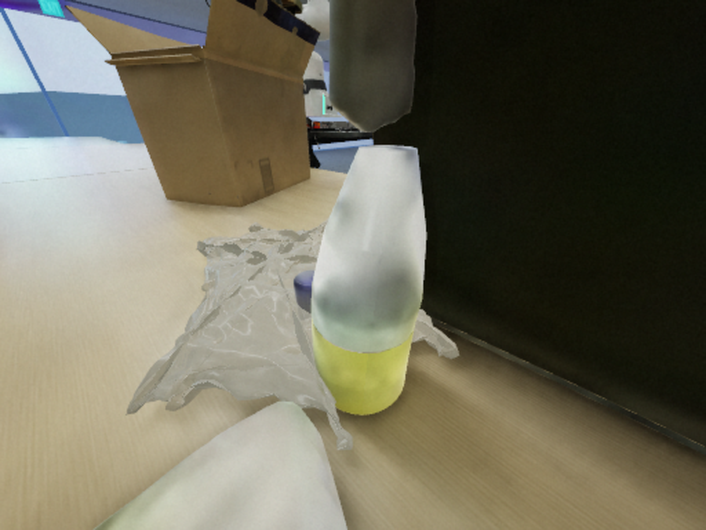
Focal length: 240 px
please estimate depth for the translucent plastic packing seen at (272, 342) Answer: Approximately 177 millimeters.
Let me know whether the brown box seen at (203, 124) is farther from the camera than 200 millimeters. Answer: yes
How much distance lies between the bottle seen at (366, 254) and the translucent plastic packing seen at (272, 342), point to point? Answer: Estimated: 115 millimeters.
